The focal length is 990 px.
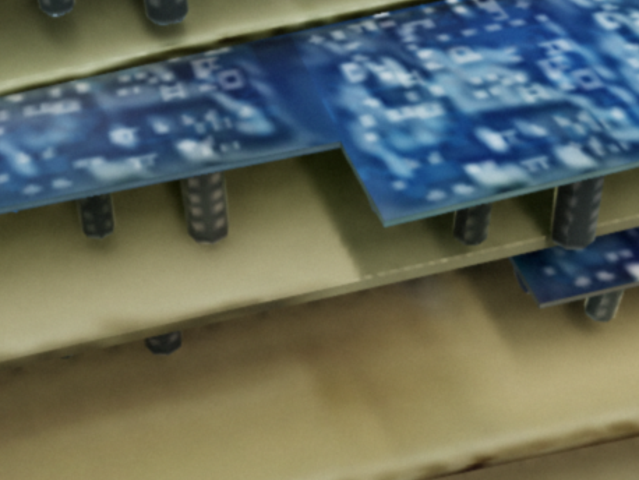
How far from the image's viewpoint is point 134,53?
14.7cm

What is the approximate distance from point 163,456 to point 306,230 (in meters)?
0.041

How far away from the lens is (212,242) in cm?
14.5

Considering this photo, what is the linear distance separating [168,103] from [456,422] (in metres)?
0.066

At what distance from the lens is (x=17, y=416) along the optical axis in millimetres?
154

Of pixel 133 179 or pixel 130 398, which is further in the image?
pixel 130 398

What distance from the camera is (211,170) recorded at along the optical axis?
0.436 feet

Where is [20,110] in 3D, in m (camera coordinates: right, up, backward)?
(-0.043, 0.019, -0.141)

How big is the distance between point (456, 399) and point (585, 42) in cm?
5.9

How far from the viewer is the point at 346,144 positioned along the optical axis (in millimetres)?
136

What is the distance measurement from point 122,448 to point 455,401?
0.172ft

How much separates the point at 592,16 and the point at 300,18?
46mm

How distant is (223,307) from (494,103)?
1.90 inches

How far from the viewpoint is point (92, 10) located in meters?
0.156

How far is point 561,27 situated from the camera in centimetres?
15.6

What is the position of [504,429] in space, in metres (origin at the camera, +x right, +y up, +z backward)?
(0.028, -0.029, -0.153)

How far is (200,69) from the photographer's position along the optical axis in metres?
0.148

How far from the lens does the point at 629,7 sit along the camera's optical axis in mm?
159

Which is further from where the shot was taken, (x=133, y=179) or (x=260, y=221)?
(x=260, y=221)

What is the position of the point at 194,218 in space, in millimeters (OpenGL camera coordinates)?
(-18, 3, -142)
